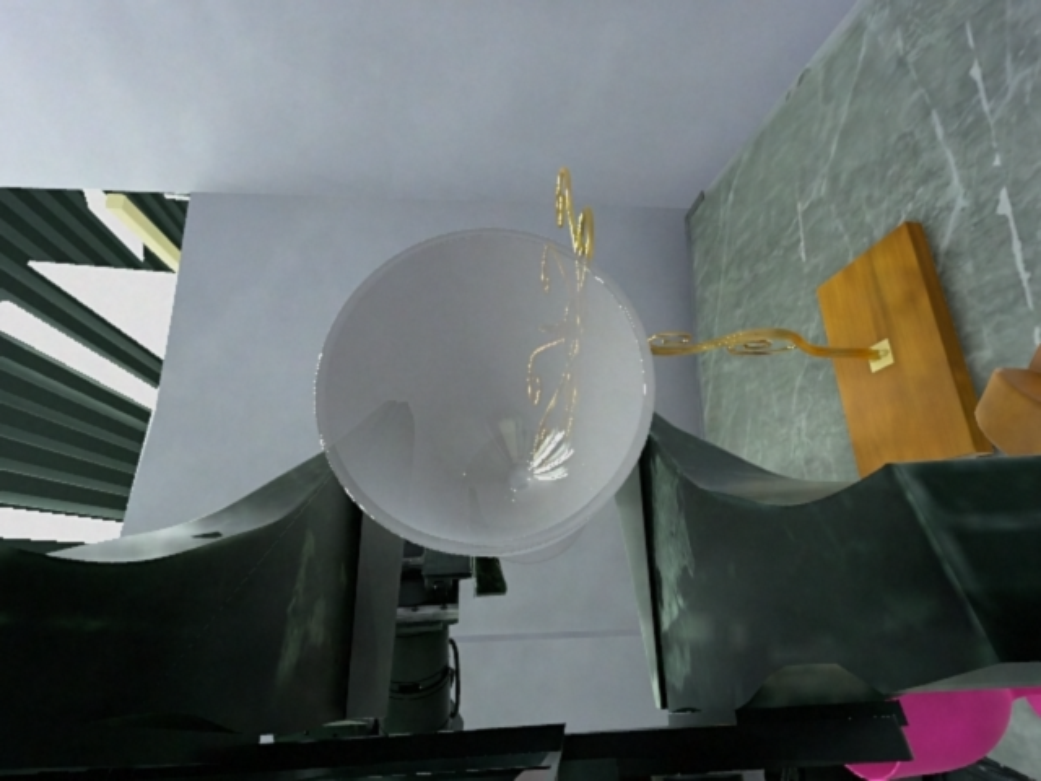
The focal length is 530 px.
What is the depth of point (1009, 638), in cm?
3.0
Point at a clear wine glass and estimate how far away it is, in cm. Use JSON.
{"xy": [506, 392], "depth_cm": 16.5}
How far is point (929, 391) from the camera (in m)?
0.440
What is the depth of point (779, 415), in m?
0.668
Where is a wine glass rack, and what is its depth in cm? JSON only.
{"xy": [875, 358], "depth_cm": 48.7}
